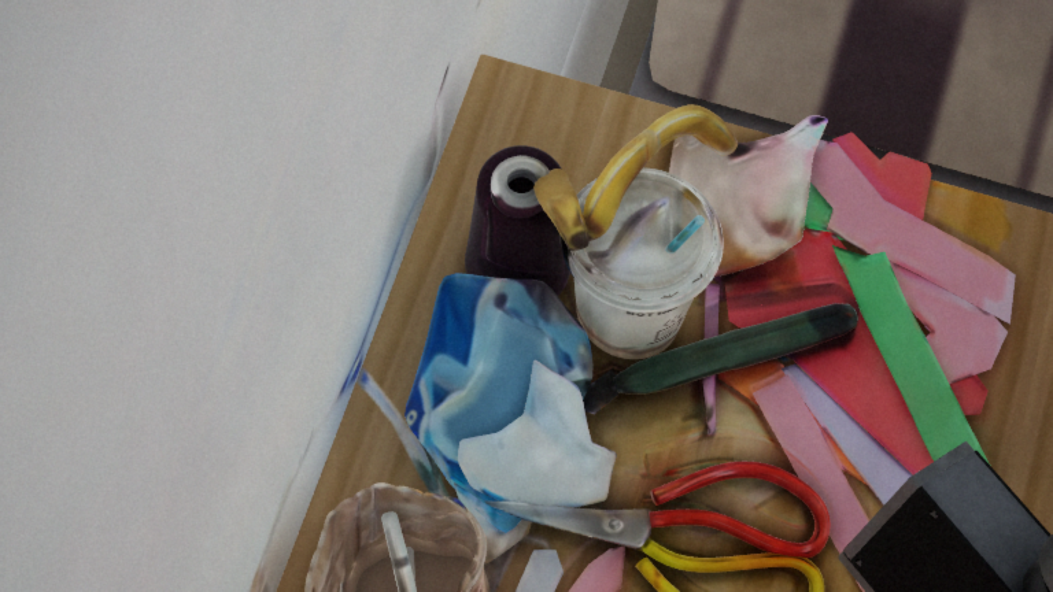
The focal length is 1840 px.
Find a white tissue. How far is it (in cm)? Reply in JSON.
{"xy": [561, 448], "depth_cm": 106.0}
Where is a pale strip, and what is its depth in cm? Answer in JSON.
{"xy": [534, 577], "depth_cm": 104.7}
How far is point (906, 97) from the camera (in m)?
1.467
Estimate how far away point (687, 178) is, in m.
1.145
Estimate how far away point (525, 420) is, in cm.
104.9
